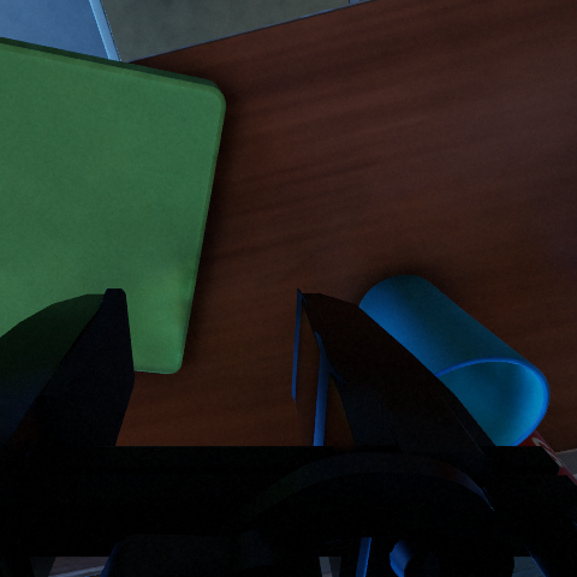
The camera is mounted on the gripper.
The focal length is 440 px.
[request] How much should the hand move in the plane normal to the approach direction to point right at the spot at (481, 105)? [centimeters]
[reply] right by 7.5 cm and up by 4.9 cm
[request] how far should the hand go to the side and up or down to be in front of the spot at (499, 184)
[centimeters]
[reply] right by 8.8 cm and up by 2.6 cm
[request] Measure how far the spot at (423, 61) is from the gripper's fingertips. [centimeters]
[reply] roughly 9.5 cm
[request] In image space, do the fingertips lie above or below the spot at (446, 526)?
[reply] above
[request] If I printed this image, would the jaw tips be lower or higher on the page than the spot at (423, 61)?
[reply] lower
